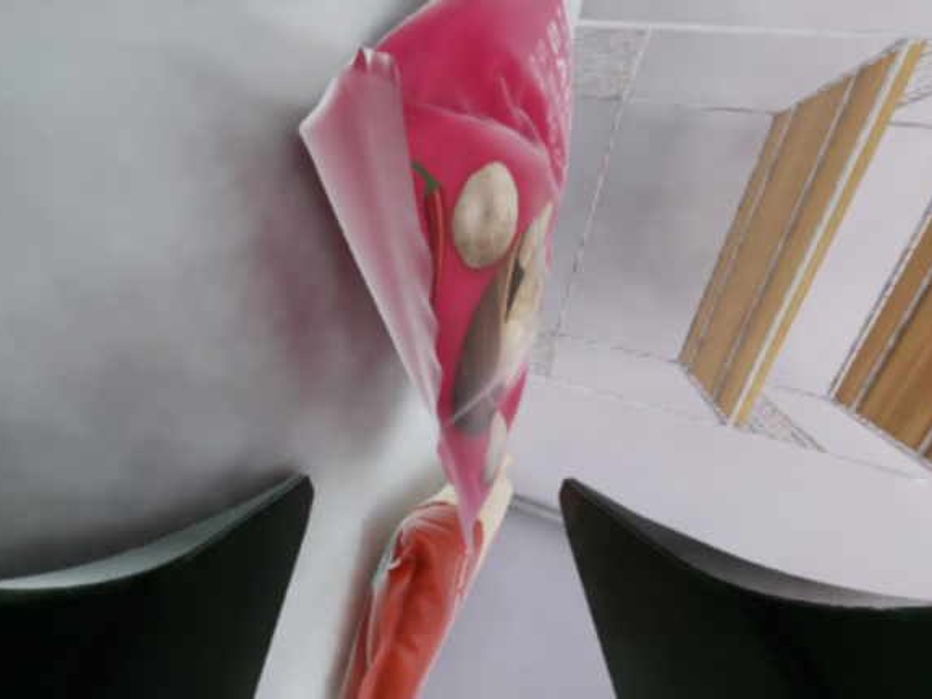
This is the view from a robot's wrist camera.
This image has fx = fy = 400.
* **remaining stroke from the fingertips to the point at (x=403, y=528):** 1.7 inches
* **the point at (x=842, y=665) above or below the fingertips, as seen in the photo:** below
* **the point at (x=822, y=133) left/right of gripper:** right
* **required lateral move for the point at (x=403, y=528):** left
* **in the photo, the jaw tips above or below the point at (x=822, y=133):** below
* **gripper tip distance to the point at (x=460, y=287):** 2.6 inches
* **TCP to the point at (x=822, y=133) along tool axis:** 11.9 inches
